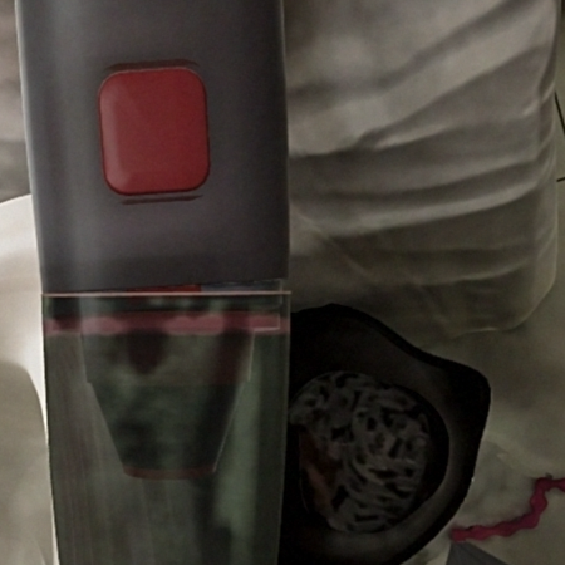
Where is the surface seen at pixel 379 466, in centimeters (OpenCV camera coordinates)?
(12.9, 25.7, 80.7)

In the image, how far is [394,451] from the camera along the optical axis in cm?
81.0

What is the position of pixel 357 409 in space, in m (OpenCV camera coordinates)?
(0.103, 0.193, 0.869)

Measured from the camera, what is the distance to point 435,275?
727mm

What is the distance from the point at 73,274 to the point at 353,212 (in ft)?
1.31

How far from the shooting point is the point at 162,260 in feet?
0.59

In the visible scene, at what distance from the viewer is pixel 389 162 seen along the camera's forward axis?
479 millimetres

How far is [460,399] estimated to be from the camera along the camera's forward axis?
0.71 metres

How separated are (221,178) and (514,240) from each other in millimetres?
564

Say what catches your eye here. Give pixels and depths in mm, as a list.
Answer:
- handheld vacuum cleaner [171, 531]: 169 mm

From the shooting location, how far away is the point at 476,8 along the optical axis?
36.0cm

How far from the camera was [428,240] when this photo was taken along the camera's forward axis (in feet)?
2.09

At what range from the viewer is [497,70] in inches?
16.35
